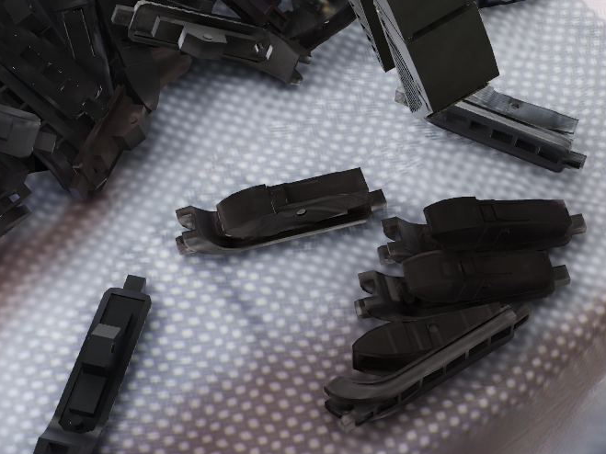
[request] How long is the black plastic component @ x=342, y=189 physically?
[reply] 5.4 cm.
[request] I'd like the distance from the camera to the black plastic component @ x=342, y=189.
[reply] 48.2 cm.
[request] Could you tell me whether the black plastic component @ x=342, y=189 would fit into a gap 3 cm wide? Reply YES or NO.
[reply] YES.
